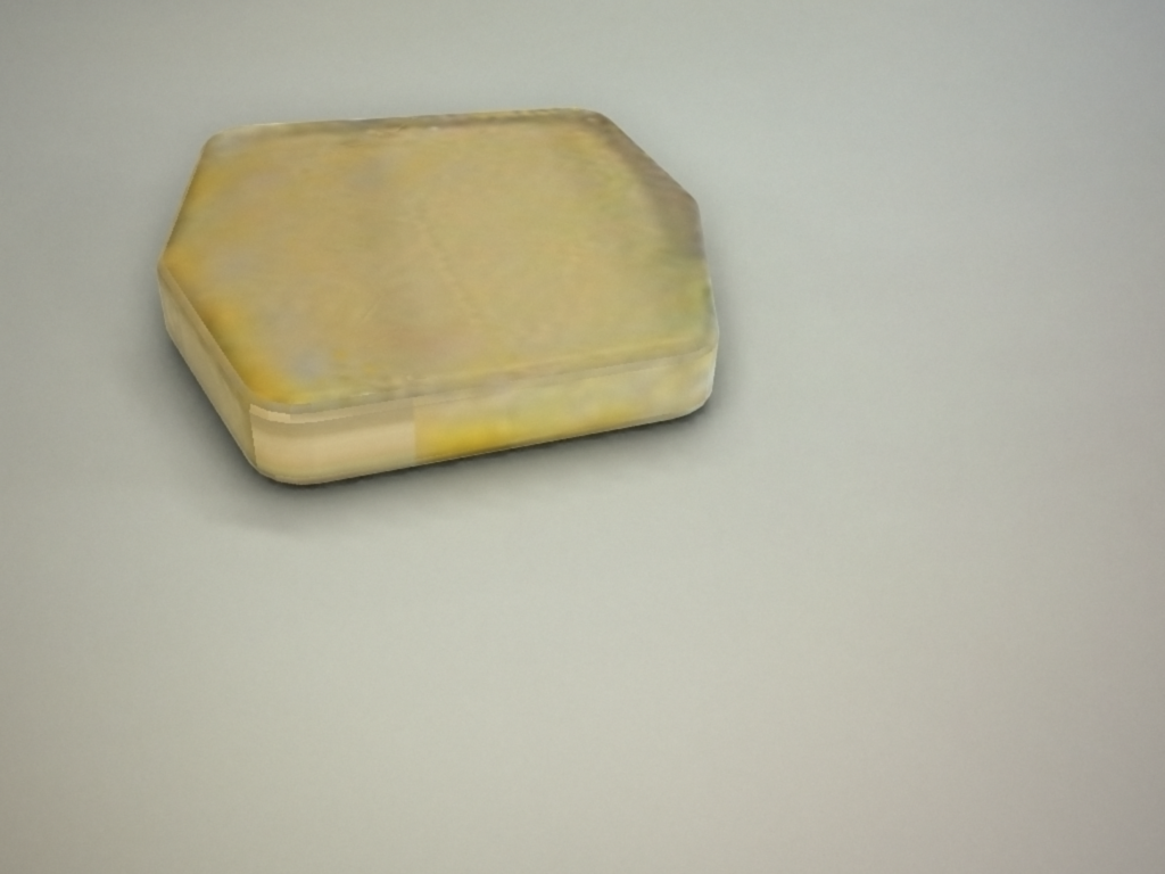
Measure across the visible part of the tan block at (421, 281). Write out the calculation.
True span ≈ 6.7 cm
Edges: (165, 323), (704, 236)
Apparent span = √((704 - 165)² + (323 - 236)²) = 546 px
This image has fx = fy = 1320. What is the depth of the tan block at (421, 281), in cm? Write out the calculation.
Depth = focal length × true span / apparent span = 1320 × 6.7 / 546 = 16.2 cm
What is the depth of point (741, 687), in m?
0.124
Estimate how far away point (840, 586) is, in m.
0.136
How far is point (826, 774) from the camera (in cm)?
11.7
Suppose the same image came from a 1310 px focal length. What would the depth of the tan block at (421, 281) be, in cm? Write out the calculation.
Depth = focal length × true span / apparent span = 1310 × 6.7 / 546 = 16.1 cm
